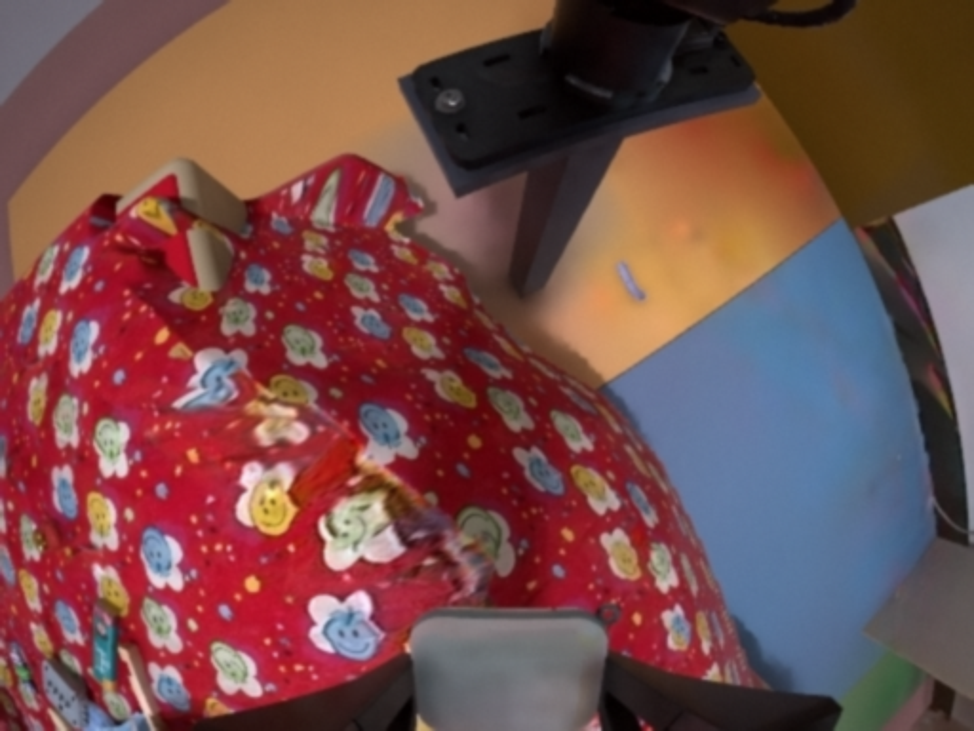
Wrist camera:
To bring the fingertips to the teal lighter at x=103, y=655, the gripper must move 27.3 cm to the left, 10.8 cm down and 7.1 cm forward.
